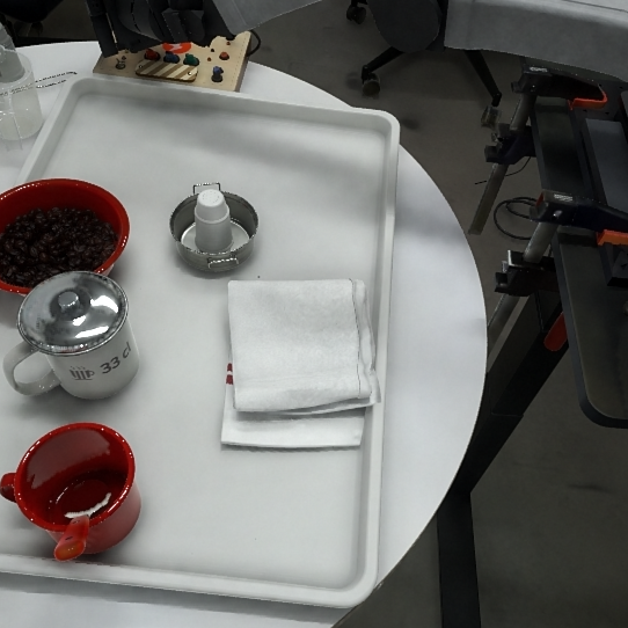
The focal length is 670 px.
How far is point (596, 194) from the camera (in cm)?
66.4
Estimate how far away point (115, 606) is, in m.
0.557
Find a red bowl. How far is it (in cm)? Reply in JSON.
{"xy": [75, 195], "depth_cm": 74.9}
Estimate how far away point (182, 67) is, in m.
0.921
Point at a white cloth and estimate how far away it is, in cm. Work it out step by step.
Location: (270, 382)
Opposite edges: (300, 280), (300, 446)
Size in the image = 446 - 280 = 166 px
Real size ≈ 16.8 cm
Distance = focal length · real size / size in the image = 670 · 16.8 / 166 = 67.8 cm
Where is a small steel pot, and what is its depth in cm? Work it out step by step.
Location: (177, 224)
Opposite edges: (176, 205), (251, 253)
Size in the image = √((251 - 176)² + (253 - 205)²) = 89 px
Real size ≈ 10.2 cm
Distance = focal length · real size / size in the image = 670 · 10.2 / 89 = 76.8 cm
